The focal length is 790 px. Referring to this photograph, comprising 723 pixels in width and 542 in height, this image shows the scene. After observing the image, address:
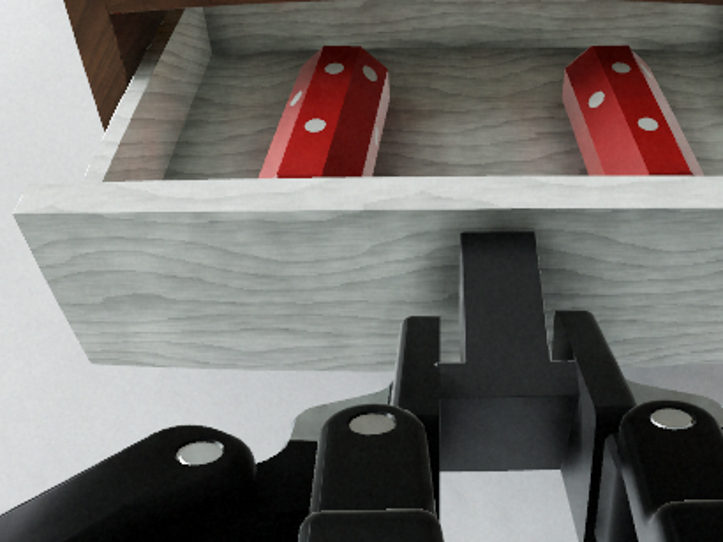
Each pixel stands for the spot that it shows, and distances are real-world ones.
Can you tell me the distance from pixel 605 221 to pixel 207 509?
7.7cm

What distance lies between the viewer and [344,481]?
7.5 centimetres

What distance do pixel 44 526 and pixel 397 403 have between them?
0.046 meters

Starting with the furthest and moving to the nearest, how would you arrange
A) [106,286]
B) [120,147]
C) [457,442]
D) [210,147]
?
[210,147], [120,147], [106,286], [457,442]

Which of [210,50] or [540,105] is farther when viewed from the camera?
[210,50]

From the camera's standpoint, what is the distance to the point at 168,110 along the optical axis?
0.194 m

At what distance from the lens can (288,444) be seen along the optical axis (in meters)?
0.094

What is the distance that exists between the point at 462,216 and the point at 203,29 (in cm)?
13.2

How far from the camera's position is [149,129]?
0.181 meters

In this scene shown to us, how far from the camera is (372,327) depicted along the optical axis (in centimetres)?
14.4

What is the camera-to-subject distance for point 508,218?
0.397ft

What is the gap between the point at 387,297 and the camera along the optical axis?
0.137 metres

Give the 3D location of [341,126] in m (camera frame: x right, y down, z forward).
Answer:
(-0.004, -0.031, 0.166)

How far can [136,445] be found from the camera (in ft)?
0.273

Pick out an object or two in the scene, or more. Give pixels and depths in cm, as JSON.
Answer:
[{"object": "red sausage", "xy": [625, 103], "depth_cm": 16.3}]

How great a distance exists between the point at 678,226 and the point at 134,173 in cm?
11.7

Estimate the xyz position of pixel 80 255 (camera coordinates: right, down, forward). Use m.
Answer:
(-0.050, -0.002, 0.135)

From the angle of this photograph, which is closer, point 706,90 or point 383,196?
point 383,196
